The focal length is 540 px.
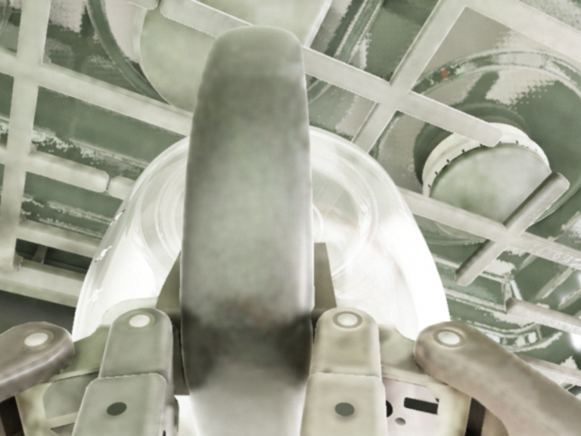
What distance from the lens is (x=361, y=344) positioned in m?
0.100

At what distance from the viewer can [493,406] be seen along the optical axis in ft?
0.292

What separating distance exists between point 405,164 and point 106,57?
7.31 inches

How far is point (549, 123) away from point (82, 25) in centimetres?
26.7

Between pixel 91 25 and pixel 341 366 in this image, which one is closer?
pixel 341 366

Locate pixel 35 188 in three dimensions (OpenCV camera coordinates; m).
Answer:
(-0.155, -0.018, 0.327)

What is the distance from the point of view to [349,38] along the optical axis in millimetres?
283

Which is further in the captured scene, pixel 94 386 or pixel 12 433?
pixel 12 433

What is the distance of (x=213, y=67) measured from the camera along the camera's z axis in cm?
14.3

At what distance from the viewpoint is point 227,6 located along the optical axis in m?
0.241

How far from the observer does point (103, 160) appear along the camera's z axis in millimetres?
331

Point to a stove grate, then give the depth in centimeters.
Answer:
(16,154), 25.4 centimeters

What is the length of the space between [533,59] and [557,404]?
10.07 inches

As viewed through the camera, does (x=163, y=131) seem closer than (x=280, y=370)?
No

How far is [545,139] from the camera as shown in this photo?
0.329m

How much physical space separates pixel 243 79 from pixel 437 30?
116 millimetres

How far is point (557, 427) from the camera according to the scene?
0.081 m

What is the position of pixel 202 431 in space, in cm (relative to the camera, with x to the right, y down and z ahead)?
(-2.1, 5.1, 13.0)
